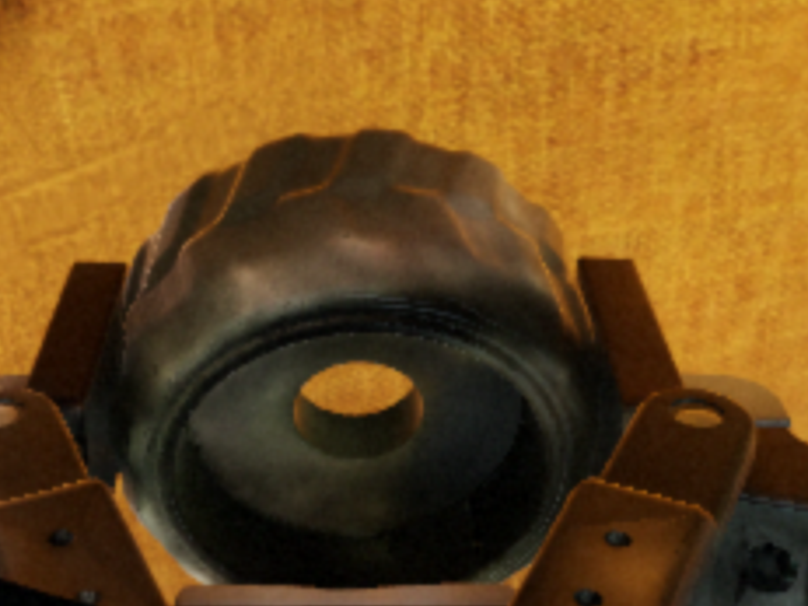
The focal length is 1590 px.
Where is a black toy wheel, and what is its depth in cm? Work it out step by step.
Location: (222, 499)
Opposite edges: (116, 357), (598, 357)
Apparent span = 598 - 116 = 482 px
Physical span ≈ 5.4 cm
Distance = focal length × physical span / apparent span = 1590 × 5.4 / 482 = 17.8 cm
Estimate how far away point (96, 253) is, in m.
0.299
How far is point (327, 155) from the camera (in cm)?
18.6
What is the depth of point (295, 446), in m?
0.193
